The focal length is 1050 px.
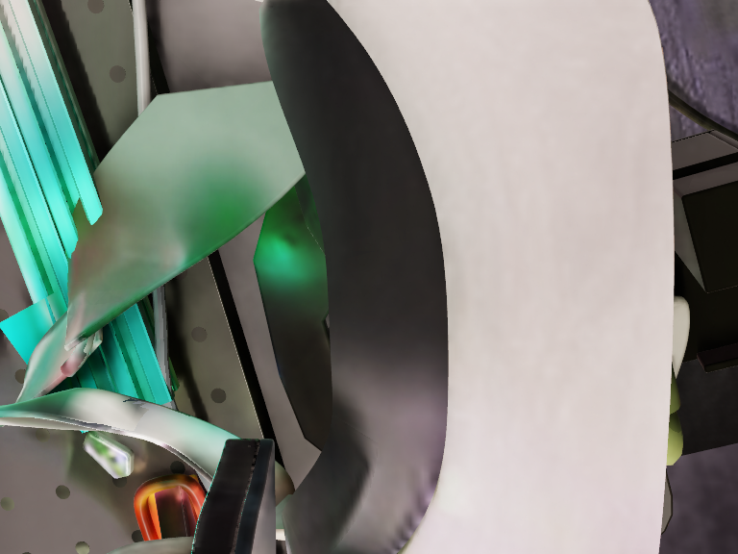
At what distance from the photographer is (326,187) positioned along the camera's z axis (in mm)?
245

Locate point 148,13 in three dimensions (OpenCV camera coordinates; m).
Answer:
(-0.082, -0.097, 0.388)

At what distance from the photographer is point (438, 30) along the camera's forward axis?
0.22 meters

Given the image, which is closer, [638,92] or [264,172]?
[638,92]

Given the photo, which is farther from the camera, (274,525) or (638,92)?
(638,92)

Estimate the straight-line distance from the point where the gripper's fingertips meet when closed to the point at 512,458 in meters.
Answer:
0.04

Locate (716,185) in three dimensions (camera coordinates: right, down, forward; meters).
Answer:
(0.099, -0.026, 0.305)

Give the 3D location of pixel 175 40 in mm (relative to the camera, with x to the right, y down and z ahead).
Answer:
(-72, -88, 389)

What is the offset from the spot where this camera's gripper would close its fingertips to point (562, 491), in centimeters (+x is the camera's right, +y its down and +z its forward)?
(1.1, 1.1, 3.6)

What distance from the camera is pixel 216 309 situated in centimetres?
39.8

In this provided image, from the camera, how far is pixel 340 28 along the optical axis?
24.2 cm

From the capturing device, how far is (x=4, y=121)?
0.37 metres

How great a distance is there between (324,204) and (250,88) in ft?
0.36

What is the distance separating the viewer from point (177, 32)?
38.8 centimetres

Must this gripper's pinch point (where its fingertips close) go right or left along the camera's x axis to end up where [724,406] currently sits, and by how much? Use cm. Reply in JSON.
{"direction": "right", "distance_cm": 39.4}

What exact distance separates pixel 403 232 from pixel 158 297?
0.17 metres

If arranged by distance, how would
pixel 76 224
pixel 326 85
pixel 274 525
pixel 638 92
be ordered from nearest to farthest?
pixel 274 525 → pixel 638 92 → pixel 326 85 → pixel 76 224

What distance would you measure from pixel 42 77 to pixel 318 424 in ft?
0.54

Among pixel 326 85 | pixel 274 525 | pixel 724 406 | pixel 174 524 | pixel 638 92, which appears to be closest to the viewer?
pixel 274 525

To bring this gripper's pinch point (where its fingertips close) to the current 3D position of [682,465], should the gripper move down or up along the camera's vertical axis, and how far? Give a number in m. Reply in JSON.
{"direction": "down", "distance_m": 0.197}

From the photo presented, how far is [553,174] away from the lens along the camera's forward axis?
19.9cm

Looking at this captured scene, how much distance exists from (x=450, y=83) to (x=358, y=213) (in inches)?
1.41

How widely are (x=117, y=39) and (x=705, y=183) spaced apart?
209 mm

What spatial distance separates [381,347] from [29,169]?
194 mm

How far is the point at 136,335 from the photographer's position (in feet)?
1.24

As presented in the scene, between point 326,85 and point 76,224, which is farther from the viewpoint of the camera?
point 76,224

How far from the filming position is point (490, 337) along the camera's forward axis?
0.701 feet
